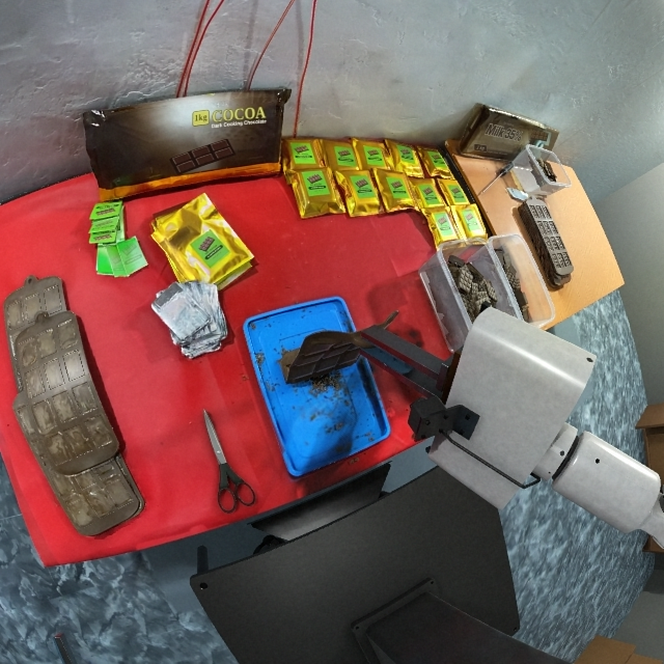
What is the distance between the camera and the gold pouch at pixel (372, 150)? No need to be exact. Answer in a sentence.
The gold pouch at pixel (372, 150) lies at roughly 63cm from the camera.

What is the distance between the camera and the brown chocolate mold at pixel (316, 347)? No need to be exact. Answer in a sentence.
The brown chocolate mold at pixel (316, 347) lies at roughly 35cm from the camera.

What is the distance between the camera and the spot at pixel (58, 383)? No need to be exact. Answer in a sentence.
The spot at pixel (58, 383) lies at roughly 34cm from the camera.

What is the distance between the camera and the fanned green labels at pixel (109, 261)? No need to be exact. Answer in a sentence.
The fanned green labels at pixel (109, 261) lies at roughly 41cm from the camera.

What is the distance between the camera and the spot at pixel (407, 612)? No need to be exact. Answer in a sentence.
The spot at pixel (407, 612) lies at roughly 44cm from the camera.

